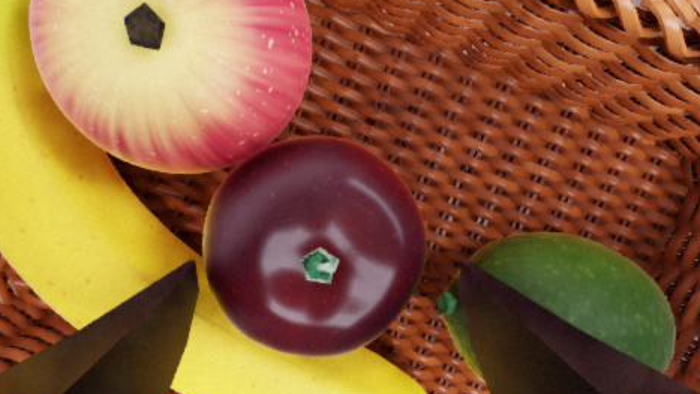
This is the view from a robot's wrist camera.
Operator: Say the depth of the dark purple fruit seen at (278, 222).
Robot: 4.4 in
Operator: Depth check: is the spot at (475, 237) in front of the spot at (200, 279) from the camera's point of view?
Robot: no
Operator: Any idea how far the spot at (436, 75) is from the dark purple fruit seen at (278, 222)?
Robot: 3.6 in
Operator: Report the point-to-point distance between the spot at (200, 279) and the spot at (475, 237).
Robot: 4.2 in
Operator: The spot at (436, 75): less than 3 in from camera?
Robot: no
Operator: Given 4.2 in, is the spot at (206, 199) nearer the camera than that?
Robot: no
